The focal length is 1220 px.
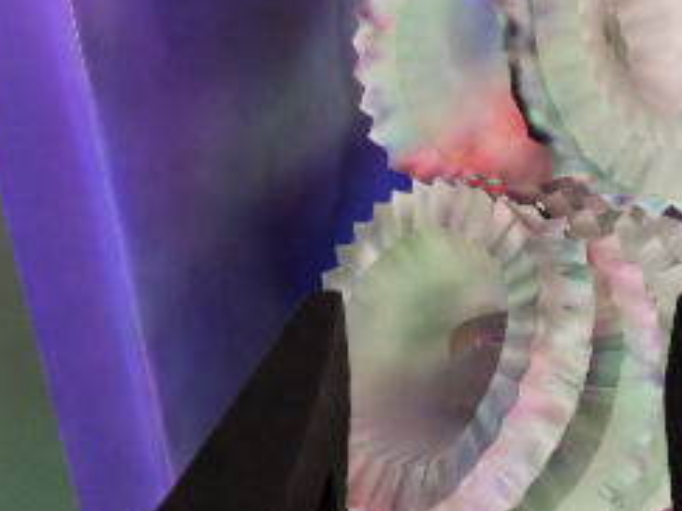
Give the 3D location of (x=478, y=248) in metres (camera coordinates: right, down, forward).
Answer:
(0.023, -0.001, 0.203)

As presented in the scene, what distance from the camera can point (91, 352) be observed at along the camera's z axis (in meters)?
0.20

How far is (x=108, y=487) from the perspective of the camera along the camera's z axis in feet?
0.68

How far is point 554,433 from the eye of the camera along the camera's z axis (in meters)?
0.18

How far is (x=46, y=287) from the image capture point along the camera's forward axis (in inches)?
7.59

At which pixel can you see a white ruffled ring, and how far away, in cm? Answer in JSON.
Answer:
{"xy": [450, 270], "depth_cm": 21.4}

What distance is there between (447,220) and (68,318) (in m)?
0.06

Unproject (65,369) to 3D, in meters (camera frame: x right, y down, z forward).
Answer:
(-0.043, 0.017, 0.199)

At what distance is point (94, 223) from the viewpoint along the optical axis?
18.4 cm

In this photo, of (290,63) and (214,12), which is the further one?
(290,63)

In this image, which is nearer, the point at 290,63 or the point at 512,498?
the point at 512,498

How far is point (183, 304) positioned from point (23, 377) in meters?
0.81

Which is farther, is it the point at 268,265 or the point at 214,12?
the point at 268,265

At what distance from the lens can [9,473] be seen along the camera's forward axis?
102.9 cm

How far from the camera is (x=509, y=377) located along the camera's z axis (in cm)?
18.3

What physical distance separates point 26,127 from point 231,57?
38mm

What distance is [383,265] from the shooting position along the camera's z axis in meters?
0.22

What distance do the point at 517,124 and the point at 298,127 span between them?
0.04 m
